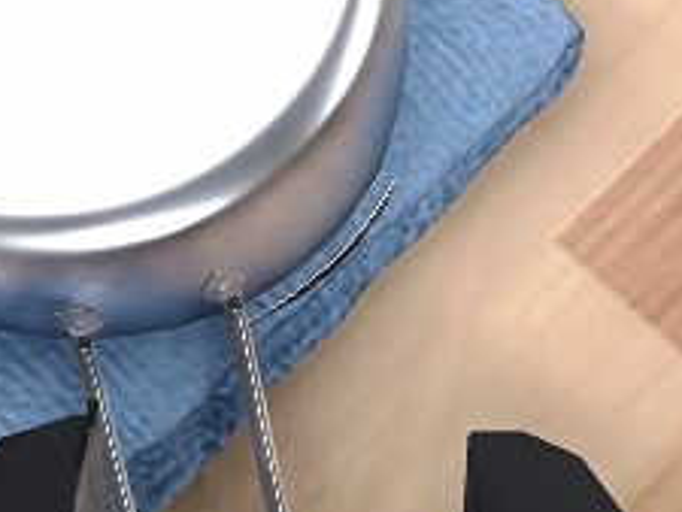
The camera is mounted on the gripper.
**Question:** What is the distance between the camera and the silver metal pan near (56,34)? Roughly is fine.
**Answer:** Around 21 centimetres.

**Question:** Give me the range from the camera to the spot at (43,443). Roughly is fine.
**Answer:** Around 16 centimetres.

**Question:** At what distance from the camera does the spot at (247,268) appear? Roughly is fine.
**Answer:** Around 22 centimetres.

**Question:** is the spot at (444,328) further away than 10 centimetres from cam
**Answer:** Yes.

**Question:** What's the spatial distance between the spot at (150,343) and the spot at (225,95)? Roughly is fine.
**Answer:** Around 4 centimetres.

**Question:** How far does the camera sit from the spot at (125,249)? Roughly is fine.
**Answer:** Around 20 centimetres.

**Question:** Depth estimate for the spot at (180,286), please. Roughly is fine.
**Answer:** Around 21 centimetres.

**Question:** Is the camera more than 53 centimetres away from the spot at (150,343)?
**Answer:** No.

